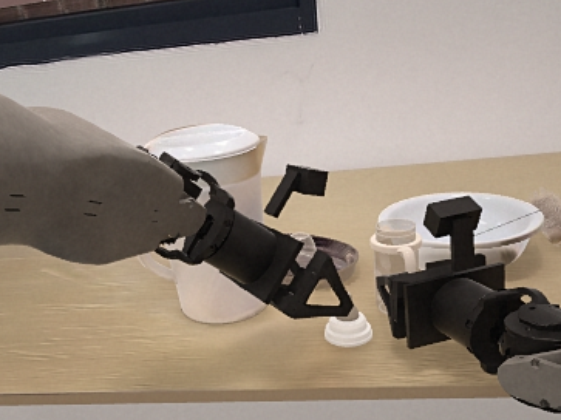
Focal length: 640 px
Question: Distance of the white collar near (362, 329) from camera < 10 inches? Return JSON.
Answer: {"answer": false}

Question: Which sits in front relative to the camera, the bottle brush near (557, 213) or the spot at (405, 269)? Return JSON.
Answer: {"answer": "spot at (405, 269)"}

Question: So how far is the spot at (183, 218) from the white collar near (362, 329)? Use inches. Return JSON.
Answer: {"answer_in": 10.5}

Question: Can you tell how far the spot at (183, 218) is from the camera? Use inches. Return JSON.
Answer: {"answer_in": 20.6}

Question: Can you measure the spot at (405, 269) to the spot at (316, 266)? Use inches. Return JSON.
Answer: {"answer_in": 5.6}

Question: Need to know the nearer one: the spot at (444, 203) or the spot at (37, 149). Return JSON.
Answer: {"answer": "spot at (37, 149)"}

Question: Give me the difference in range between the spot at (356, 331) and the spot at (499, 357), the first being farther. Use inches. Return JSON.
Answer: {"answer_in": 4.5}

